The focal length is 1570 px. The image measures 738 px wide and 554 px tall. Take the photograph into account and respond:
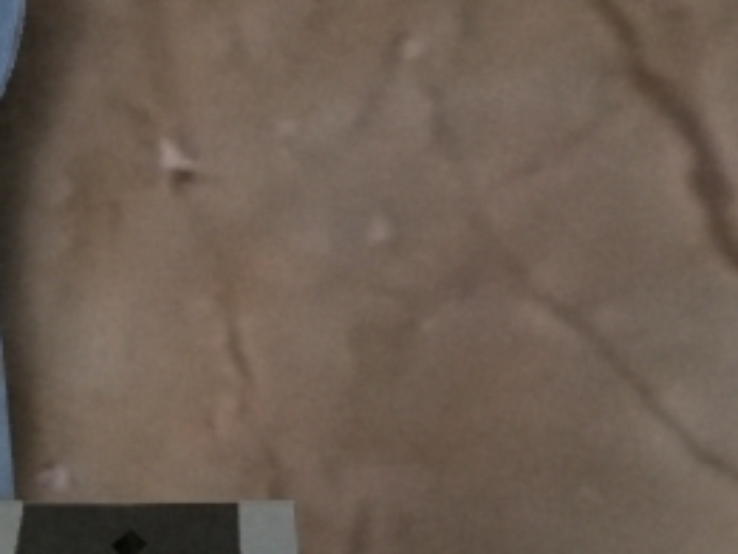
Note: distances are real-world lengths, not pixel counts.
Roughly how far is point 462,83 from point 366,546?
0.245 ft

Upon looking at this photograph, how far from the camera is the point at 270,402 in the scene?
0.795ft

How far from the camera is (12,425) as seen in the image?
24.0 cm

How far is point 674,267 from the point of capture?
0.796 feet

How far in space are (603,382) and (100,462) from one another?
0.08m

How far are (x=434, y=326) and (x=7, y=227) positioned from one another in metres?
0.07

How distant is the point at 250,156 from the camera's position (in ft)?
0.76

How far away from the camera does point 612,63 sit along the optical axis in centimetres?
23.4

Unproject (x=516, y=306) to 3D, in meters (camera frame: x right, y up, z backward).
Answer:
(0.022, -0.005, -0.242)

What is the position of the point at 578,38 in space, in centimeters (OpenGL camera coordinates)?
(3.0, 3.5, -23.2)

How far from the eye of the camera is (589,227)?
240 mm

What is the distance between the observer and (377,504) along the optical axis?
248 mm

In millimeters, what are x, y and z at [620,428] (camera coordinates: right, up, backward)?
(39, -23, -249)

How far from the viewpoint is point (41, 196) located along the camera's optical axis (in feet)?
0.76

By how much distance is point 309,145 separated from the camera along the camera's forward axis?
0.23 meters
